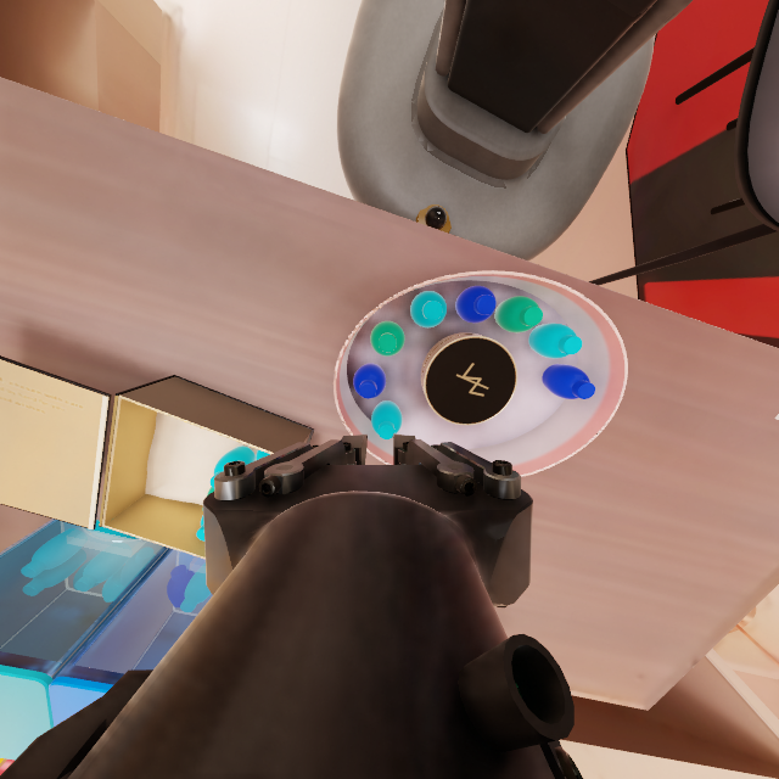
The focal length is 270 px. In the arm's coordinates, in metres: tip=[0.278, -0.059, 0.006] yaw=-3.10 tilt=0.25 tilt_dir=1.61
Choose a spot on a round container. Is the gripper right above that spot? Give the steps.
Round container: at (475, 387)
Where the gripper would land: (381, 428)
Offset right in the picture ≈ 0.073 m
Offset up in the picture ≈ 0.029 m
Picture right, in the arm's axes = (cos(yaw), sin(yaw)) = (cos(-3.10), sin(-3.10)) = (-0.999, -0.042)
Picture up, in the arm's axes = (-sin(yaw), cos(yaw)) = (0.042, -0.999)
Move = offset right · picture right + offset up · picture up = 0.073 · (-0.999, -0.042) + 0.029 · (0.042, -0.999) = (-0.072, -0.032) m
New position = tip + move = (0.278, -0.059) + (-0.072, -0.032) = (0.206, -0.091) m
Distance to move = √((-0.072)² + (-0.032)²) = 0.079 m
Lined up (within 0.02 m)? 0.079 ≥ 0.02, so no
